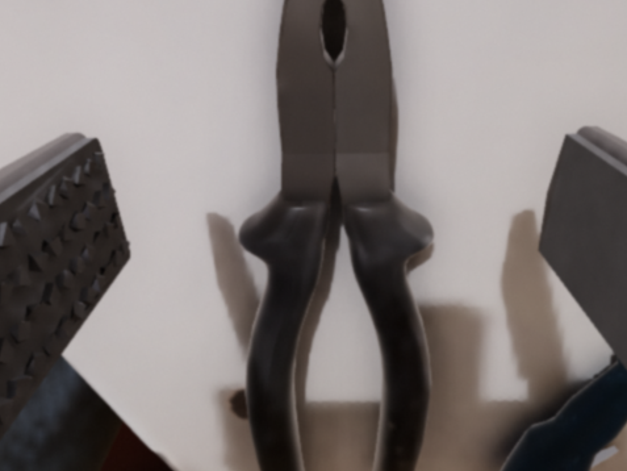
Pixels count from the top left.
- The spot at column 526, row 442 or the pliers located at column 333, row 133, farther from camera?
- The spot at column 526, row 442
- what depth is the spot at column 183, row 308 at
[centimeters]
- 16.4 centimeters
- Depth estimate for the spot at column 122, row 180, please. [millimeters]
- 142 millimeters
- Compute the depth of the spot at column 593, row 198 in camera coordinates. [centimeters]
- 7.3 centimeters
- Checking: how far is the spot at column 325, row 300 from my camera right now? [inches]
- 6.3 inches
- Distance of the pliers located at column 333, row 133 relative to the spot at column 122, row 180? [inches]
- 2.6 inches
